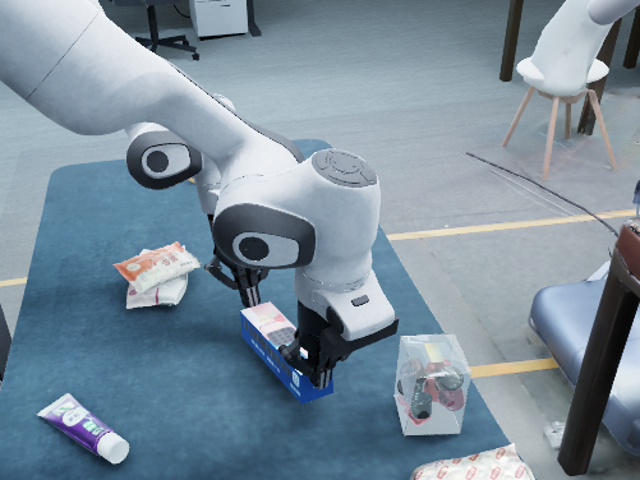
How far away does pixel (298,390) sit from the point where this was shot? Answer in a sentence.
From the lens, pixel (298,390) is about 93 centimetres away.
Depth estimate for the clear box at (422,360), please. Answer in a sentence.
The z-distance from the camera to the clear box at (422,360) is 91 centimetres.
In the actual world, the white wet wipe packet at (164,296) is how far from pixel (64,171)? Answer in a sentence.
The real-world distance between the white wet wipe packet at (164,296) and pixel (64,171) is approximately 65 centimetres.
